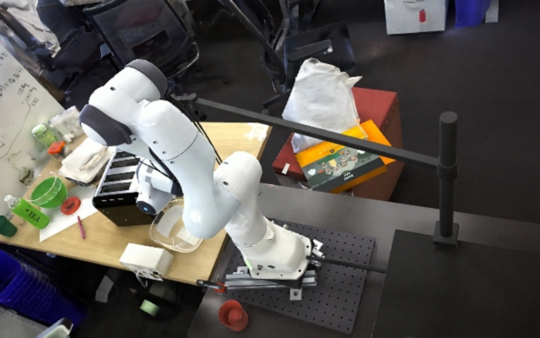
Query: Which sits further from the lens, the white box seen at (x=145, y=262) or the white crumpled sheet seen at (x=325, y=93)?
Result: Comparing the white crumpled sheet seen at (x=325, y=93) with the white box seen at (x=145, y=262), the object at greater depth is the white crumpled sheet.
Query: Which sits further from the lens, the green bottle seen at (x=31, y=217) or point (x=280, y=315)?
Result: Comparing point (x=280, y=315) with the green bottle seen at (x=31, y=217), the object at greater depth is the green bottle seen at (x=31, y=217).
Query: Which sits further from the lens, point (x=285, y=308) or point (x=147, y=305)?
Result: Comparing point (x=147, y=305) with point (x=285, y=308), the object at greater depth is point (x=147, y=305).
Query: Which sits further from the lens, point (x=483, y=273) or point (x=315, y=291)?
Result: Comparing point (x=315, y=291) with point (x=483, y=273), the object at greater depth is point (x=315, y=291).
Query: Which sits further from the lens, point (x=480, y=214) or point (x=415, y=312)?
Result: Comparing point (x=415, y=312) with point (x=480, y=214), the object at greater depth is point (x=480, y=214).
